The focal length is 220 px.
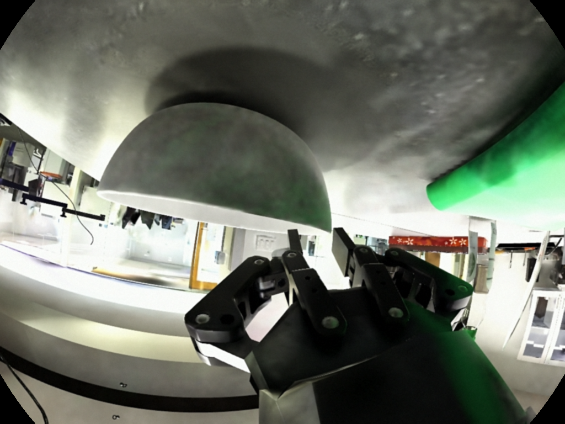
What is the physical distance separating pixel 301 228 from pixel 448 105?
0.156 meters

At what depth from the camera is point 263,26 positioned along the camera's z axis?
0.215 feet

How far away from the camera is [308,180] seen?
11.0cm

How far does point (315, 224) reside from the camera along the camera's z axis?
10.9cm

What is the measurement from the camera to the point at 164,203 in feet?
0.673

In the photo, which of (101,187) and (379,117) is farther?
(379,117)

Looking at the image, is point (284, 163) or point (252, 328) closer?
point (284, 163)

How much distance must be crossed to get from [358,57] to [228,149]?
6.8 cm

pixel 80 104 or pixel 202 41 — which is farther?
pixel 80 104

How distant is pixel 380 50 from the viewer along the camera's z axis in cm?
6.8

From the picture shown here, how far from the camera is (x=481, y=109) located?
7.7 cm

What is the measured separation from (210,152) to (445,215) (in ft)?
1.339

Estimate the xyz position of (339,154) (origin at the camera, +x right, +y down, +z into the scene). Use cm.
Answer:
(4.8, -4.8, 18.0)

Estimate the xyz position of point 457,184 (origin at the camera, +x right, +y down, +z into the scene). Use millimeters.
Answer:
(141, -22, 142)

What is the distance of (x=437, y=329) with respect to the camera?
6.4 centimetres

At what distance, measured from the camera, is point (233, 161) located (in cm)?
8.7

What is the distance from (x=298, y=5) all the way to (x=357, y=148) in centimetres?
12.2
